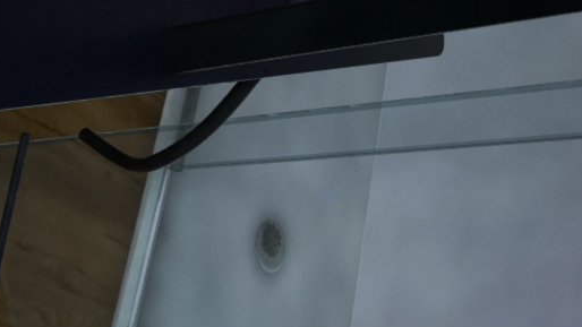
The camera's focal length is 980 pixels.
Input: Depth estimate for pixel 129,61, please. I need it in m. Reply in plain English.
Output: I'd say 0.514 meters.
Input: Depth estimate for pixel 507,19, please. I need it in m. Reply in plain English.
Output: I'd say 0.435 meters.
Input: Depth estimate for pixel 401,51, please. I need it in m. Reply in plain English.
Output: I'd say 0.797 meters.
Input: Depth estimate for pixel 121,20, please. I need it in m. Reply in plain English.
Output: I'd say 0.511 meters.
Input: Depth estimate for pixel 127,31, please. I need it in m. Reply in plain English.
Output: I'd say 0.514 meters.
